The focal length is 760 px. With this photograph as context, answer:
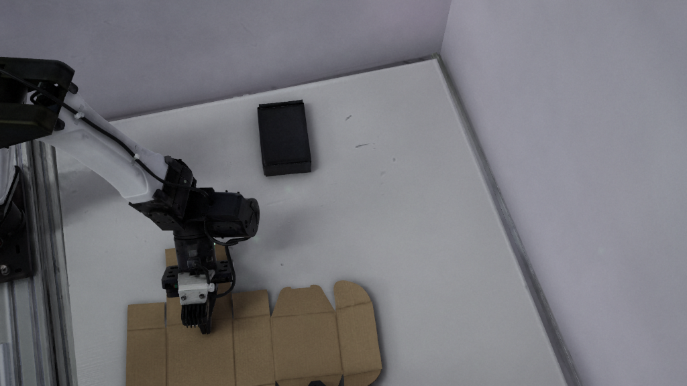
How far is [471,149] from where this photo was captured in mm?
1335

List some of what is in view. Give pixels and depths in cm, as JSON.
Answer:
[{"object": "black rectangular box", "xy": [278, 153], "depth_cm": 128.8}]

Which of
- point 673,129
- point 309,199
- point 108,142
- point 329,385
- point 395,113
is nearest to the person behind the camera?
point 673,129

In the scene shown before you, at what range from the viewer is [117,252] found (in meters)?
1.225

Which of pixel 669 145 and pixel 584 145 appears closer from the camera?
pixel 669 145

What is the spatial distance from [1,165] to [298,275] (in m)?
0.465

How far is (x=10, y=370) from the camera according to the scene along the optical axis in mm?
1114

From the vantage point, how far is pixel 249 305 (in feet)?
3.871

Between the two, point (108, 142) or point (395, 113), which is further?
point (395, 113)

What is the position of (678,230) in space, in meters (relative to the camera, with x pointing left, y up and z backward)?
(-0.357, -0.040, -0.814)

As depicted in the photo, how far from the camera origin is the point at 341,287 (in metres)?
1.188

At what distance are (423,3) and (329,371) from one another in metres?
0.644

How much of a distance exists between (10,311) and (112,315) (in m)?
0.152

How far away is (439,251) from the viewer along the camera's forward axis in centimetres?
123.9

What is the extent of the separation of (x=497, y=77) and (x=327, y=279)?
1.372 ft

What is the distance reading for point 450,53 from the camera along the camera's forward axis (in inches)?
55.27

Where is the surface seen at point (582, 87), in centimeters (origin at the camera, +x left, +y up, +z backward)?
(-29.6, 13.1, -94.9)

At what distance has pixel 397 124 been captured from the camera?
135.6 centimetres
